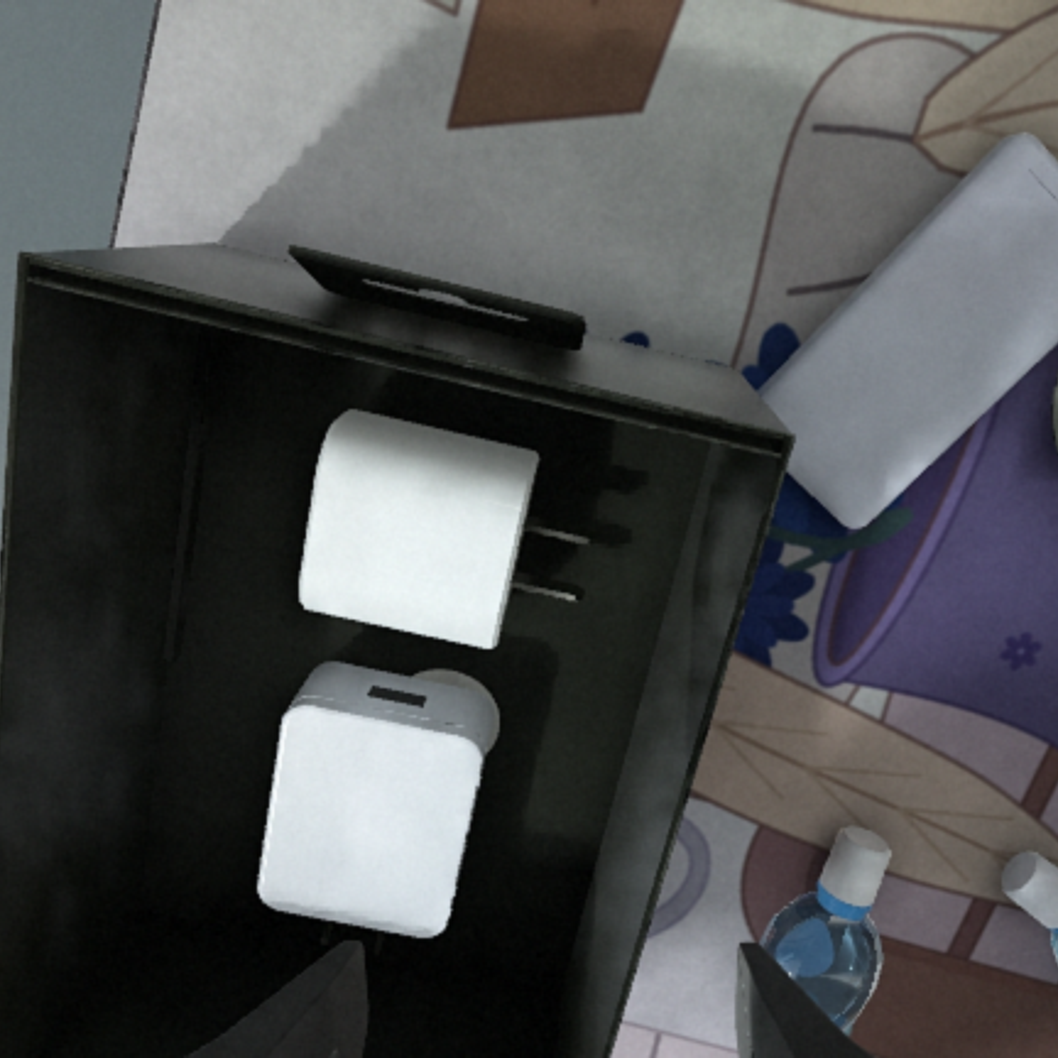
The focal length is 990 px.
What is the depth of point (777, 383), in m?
0.21
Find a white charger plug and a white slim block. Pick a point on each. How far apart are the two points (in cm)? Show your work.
White charger plug: at (385, 755), depth ≈ 21.7 cm
White slim block: at (941, 344), depth ≈ 20.9 cm
Gap across the image ≈ 14.8 cm
Depth gap = 21.7 - 20.9 = 0.8 cm
Straight-line distance = √(gap across the image² + depth gap²) = √(14.8² + 0.8²) = 14.8 cm
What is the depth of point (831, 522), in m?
0.23
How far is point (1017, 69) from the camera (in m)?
0.20
